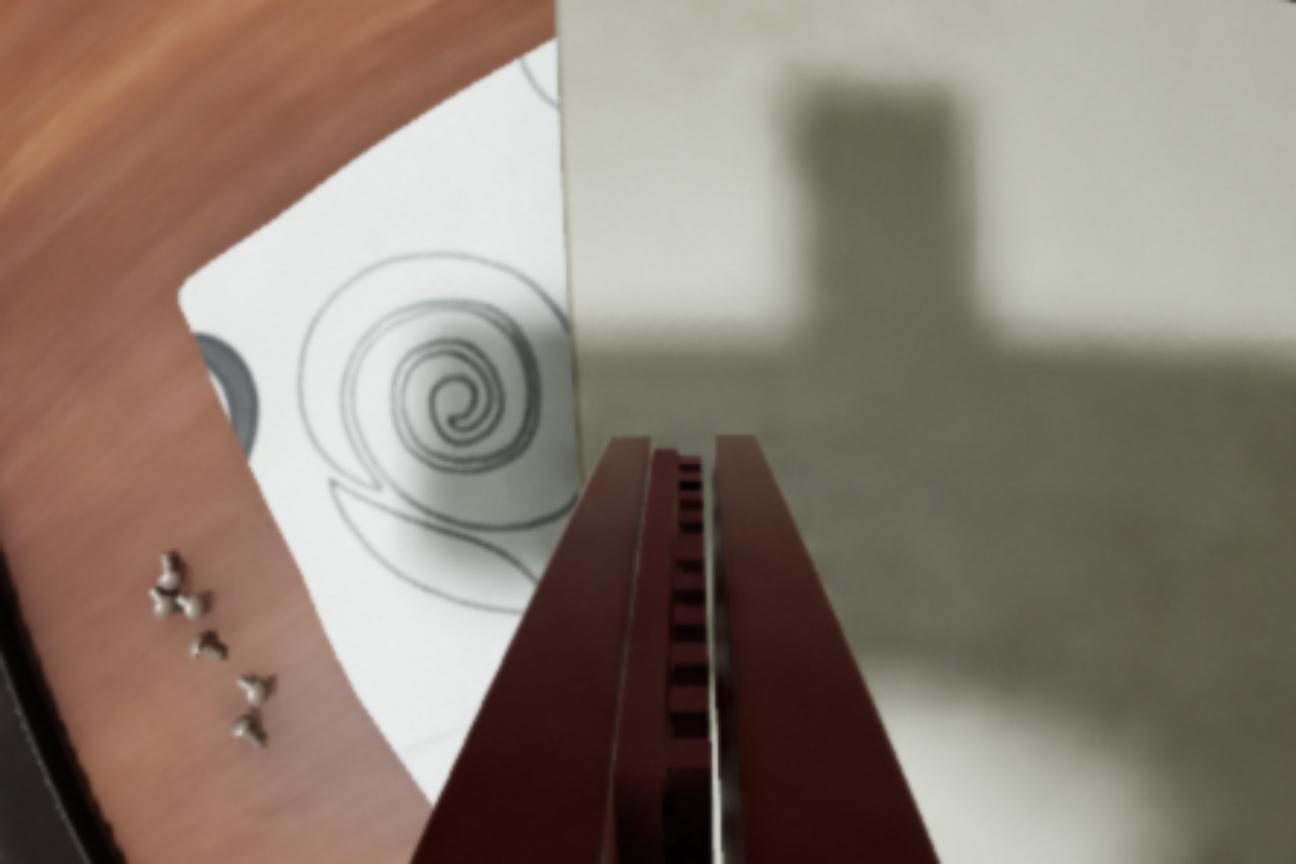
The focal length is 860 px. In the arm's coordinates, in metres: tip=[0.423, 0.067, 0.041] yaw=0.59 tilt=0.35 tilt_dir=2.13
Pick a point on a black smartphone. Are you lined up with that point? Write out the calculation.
Black smartphone: pixel (18, 827)
Spot straight below the gripper: (685, 530)
Error right in the picture ~ -0.165 m
Error up in the picture ~ -0.072 m
Picture right, in the arm's axes = (cos(yaw), sin(yaw)) = (cos(0.59), sin(0.59)) = (0.831, 0.556)
Picture up, in the arm's axes = (-sin(yaw), cos(yaw)) = (-0.556, 0.831)
Move = error right * picture right + error up * picture up = -0.165 * (0.831, 0.556) + (-0.072) * (-0.556, 0.831) = (-0.097, -0.152) m
Target = tip + move = (0.423, 0.067) + (-0.097, -0.152) = (0.326, -0.085) m
Length of the move = sqrt((-0.097)**2 + (-0.152)**2) = 0.180 m
Lined up (within 0.02 m)? 0.180 >= 0.02, so no
